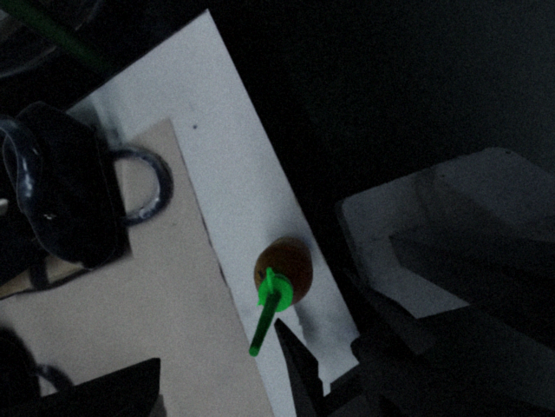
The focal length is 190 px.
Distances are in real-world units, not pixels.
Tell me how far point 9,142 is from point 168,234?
20.3 cm

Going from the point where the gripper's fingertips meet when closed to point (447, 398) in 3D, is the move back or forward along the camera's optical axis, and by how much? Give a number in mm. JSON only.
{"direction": "back", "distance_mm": 38}

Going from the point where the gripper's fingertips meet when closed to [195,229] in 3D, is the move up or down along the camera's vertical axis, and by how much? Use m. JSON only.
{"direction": "up", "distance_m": 0.032}

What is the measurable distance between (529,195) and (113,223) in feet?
2.95

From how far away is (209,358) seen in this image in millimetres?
276

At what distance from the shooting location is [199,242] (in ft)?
0.93

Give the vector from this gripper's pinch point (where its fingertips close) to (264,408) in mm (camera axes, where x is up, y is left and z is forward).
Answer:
(-211, 11, 187)

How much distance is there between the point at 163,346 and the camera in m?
0.29

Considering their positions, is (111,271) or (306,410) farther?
(111,271)

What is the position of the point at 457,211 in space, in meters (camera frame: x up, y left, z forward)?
(-0.009, -0.531, 0.565)

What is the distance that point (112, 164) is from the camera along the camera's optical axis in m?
0.31

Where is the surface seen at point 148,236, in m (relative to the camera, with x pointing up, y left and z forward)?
(-0.043, 0.198, 0.294)

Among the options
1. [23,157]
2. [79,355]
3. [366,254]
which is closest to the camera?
[23,157]

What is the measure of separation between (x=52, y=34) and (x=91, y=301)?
390mm

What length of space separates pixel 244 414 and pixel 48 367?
13.25 inches

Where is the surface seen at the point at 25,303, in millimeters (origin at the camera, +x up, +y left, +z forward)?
(-162, 430, 327)

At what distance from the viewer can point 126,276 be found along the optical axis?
29.9 centimetres

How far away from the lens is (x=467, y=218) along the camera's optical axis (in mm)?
546

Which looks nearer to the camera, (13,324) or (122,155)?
(122,155)

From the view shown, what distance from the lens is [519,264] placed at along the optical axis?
0.969 ft

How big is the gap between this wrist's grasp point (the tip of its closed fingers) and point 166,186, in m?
0.27

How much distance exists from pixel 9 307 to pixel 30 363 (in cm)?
10.1

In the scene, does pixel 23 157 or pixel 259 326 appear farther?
pixel 23 157

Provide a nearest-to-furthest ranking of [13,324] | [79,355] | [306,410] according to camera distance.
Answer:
1. [306,410]
2. [79,355]
3. [13,324]

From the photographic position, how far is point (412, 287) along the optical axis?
2.286ft

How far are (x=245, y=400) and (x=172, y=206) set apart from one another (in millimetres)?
296

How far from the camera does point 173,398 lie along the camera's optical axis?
11.15 inches
